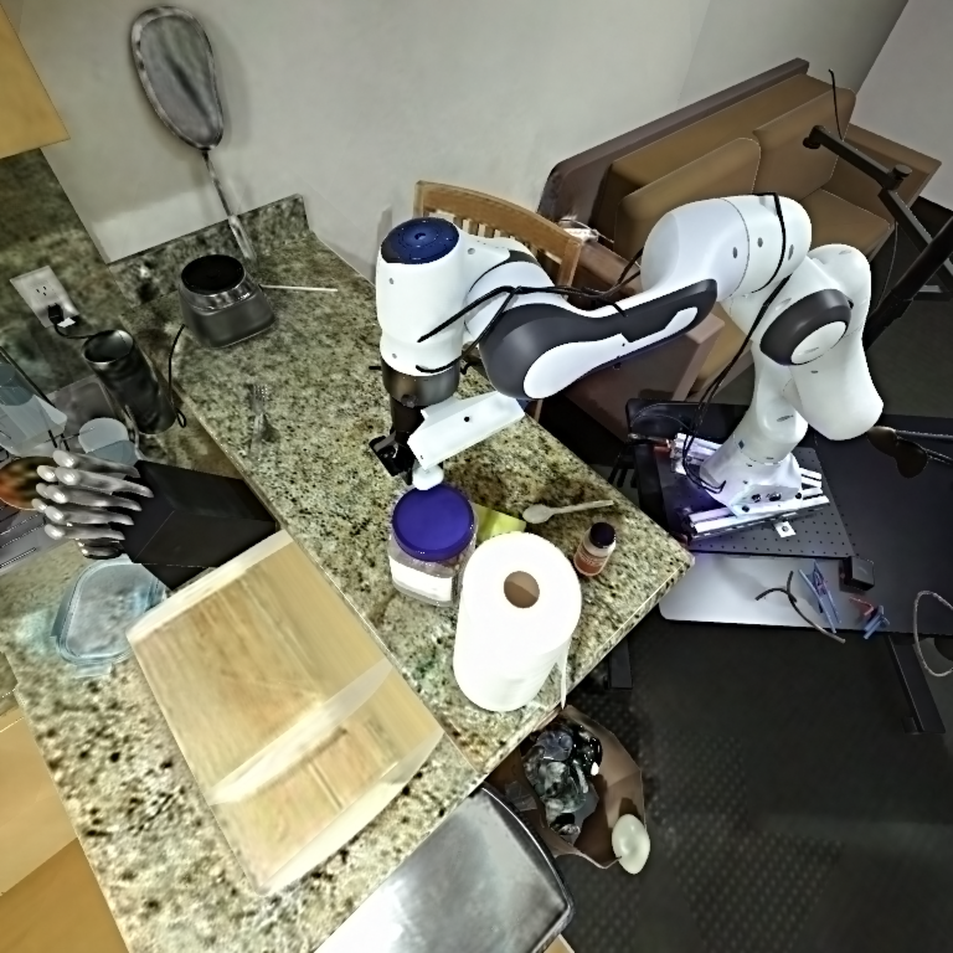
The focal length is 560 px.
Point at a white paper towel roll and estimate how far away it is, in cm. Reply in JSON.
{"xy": [544, 595], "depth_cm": 60.7}
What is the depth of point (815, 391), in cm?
89.6
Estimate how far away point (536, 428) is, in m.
1.097
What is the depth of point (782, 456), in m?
1.090
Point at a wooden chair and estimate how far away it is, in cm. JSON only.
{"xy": [477, 211], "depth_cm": 144.4}
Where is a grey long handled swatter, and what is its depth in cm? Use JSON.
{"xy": [171, 36], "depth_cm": 97.3}
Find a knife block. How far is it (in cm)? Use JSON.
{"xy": [191, 511], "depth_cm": 86.6}
